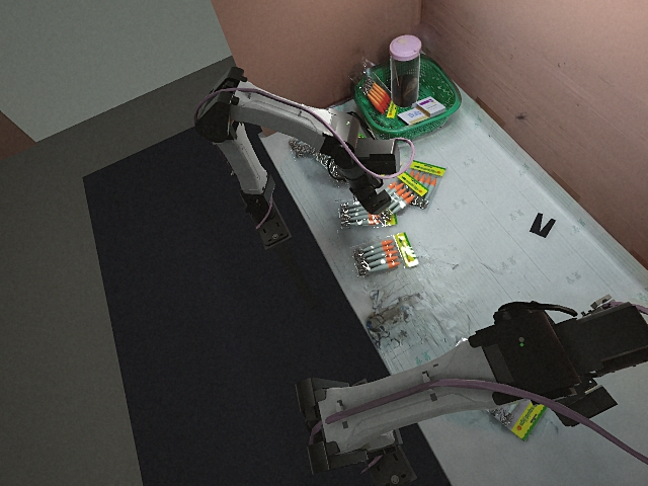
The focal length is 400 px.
> Quick one: depth of the green plastic basket @ (448, 83) in mm?
1162 mm.
> What distance is the bagged jig pack @ (365, 255) from the camera at in mm?
1013 mm.
> Work out how far the spot at pixel (559, 250) is from the camera's viewpoint. [mm]
963 mm.
> Depth to the spot at pixel (476, 461), please. [mm]
787 mm.
> Which would the camera see as farther away: the spot at pixel (622, 472) or the clear jar @ (410, 84)?
The clear jar @ (410, 84).
